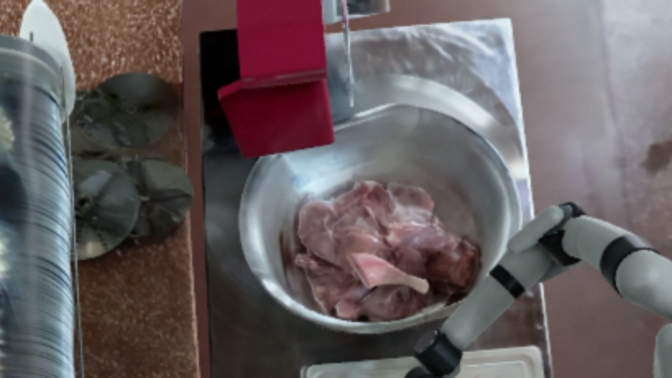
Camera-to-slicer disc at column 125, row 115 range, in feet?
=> 14.8
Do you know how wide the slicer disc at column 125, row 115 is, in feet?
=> 0.5
